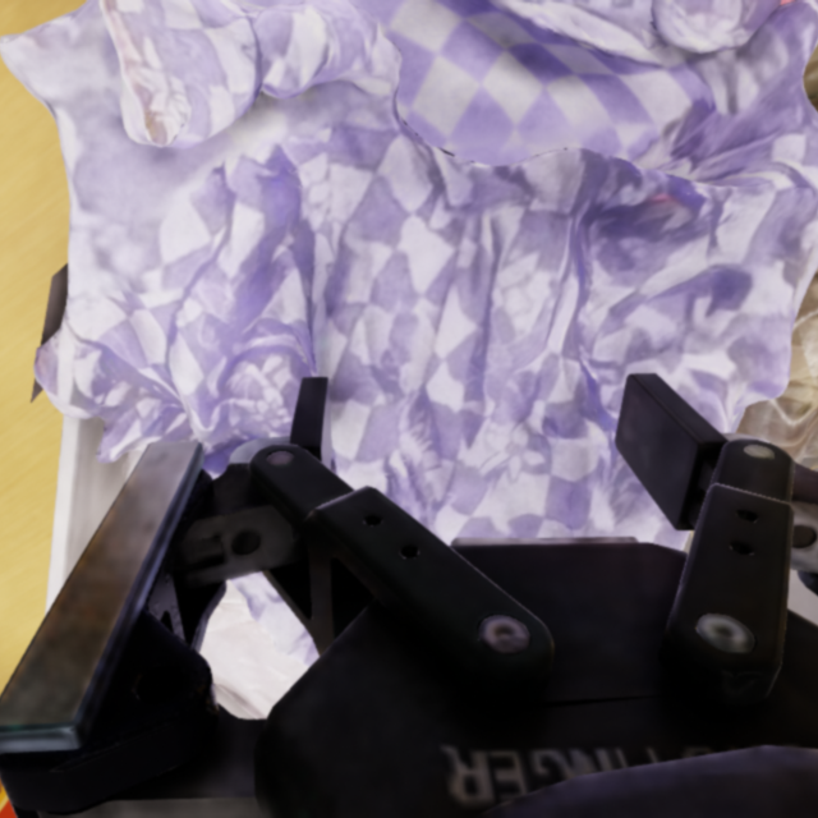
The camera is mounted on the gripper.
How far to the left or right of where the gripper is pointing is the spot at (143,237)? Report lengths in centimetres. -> Best guess: 8.7 cm to the left.
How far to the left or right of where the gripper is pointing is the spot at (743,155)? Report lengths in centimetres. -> Best guess: 7.0 cm to the right.
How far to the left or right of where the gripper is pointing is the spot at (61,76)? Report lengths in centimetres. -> Best guess: 10.3 cm to the left.
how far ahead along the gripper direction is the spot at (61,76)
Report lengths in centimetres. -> 1.7 cm along the approach axis.
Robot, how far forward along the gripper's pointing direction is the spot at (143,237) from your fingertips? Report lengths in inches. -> Approximately 0.5 in.
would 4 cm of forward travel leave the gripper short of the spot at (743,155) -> nope
